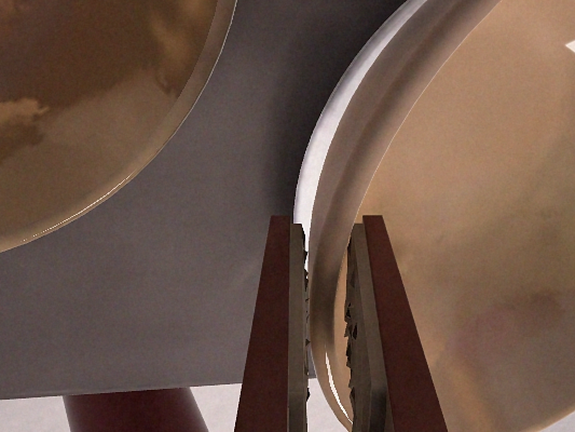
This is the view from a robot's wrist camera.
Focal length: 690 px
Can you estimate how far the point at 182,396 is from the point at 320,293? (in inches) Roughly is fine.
approx 24 inches
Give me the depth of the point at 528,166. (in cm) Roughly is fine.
18 centimeters.
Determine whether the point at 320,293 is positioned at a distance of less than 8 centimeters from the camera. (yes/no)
No
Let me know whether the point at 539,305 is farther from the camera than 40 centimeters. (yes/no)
No
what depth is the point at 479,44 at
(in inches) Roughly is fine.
I'd estimate 6 inches.
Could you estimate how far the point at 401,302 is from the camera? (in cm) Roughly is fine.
I'd estimate 10 centimeters.
